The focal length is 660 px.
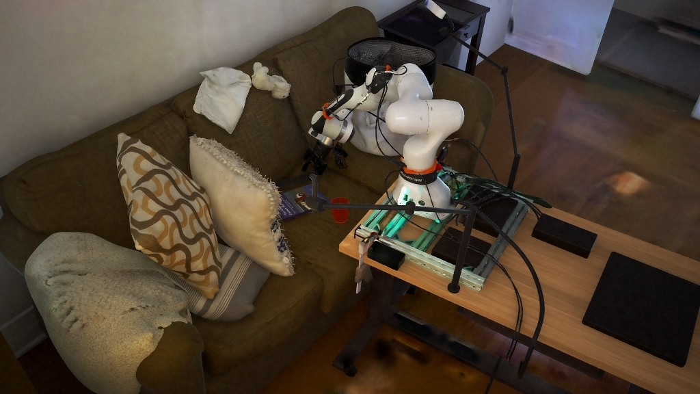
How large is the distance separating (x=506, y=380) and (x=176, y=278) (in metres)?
1.335

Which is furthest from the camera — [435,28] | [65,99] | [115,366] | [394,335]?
[435,28]

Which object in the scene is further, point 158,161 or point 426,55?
point 426,55

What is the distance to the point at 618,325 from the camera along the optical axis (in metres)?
1.972

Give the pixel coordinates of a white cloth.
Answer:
(230, 84)

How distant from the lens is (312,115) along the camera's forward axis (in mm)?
2986

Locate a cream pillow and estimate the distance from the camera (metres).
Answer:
[236, 190], 2.214 metres

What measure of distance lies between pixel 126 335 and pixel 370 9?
2.540 metres

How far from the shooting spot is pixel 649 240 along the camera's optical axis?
3435 mm

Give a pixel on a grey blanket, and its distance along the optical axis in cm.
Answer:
[106, 273], 198.1 cm

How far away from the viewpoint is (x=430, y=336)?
2.719 m

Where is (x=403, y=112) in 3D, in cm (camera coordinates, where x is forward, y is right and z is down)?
(207.0, 16.9, -26.6)

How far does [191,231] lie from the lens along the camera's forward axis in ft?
6.815

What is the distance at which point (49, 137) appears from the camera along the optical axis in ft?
7.709

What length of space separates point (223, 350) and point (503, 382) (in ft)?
3.727

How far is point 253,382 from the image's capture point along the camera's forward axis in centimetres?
242.8

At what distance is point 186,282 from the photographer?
7.267 ft

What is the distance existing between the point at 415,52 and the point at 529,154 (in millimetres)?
1340

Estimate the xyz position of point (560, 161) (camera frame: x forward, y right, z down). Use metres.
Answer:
(3.935, 1.260, -0.211)

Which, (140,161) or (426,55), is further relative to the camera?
(426,55)
